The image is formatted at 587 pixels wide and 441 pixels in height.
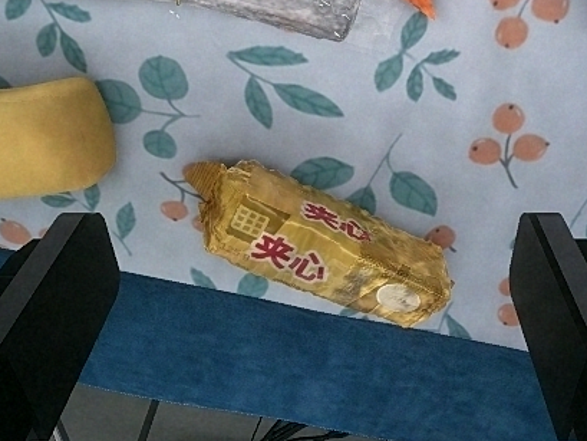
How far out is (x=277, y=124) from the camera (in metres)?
0.369

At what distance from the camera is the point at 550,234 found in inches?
4.02

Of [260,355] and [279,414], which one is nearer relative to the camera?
[260,355]

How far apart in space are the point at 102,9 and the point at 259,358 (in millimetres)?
302

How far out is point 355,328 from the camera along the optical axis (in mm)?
471

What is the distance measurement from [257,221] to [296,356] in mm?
181

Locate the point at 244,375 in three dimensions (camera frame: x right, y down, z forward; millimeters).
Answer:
(-41, 134, 513)

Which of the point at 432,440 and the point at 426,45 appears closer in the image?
the point at 426,45

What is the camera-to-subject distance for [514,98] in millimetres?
343

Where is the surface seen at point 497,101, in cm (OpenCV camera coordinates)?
(12.9, -7.5, 34.5)

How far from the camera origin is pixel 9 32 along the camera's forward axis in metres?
0.350

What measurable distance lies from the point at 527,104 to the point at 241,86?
0.182 m

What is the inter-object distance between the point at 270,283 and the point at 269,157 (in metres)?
0.111

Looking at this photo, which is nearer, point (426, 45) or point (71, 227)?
point (71, 227)

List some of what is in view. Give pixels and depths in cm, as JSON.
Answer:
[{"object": "gold snack package", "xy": [269, 207], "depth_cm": 35.3}]

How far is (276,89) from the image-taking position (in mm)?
355

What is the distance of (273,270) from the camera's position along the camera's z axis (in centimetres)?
37.6

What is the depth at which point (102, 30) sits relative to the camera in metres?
0.343
